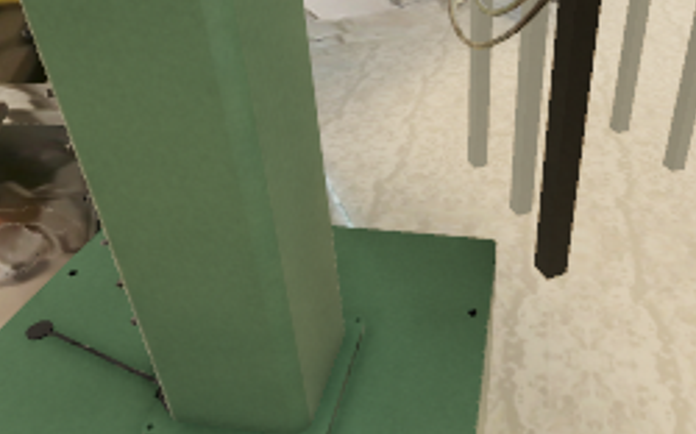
What's the range from the camera to point (x=268, y=371)?
Answer: That's 577 millimetres.
camera distance: point (x=399, y=276) less than point (x=285, y=257)?
Answer: no
Point (x=132, y=6) and point (x=430, y=432): which is further from the camera?
Answer: Point (x=430, y=432) is farther.
Am I right that point (x=179, y=6) is closer to the camera than point (x=282, y=357), or not?
Answer: yes
